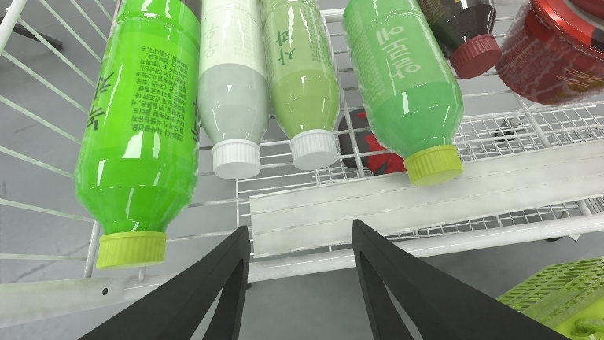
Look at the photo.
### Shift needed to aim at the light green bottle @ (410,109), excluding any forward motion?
You point straight at the light green bottle @ (410,109) after moving 2.7 in right and 1.8 in up.

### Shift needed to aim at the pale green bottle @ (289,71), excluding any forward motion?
You point straight at the pale green bottle @ (289,71) after moving 0.2 in left and 2.6 in up.

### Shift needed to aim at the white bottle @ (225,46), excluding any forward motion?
You point straight at the white bottle @ (225,46) after moving 2.0 in left and 3.2 in up.

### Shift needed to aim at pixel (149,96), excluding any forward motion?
You point straight at pixel (149,96) after moving 3.5 in left and 2.1 in up.

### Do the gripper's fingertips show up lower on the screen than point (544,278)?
No.

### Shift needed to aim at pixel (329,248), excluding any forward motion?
You point straight at pixel (329,248) after moving 2.2 in right and 9.3 in down.

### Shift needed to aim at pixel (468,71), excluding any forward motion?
You point straight at pixel (468,71) after moving 5.6 in right and 2.5 in up.

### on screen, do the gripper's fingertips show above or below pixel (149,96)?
In the picture, the gripper's fingertips are below pixel (149,96).

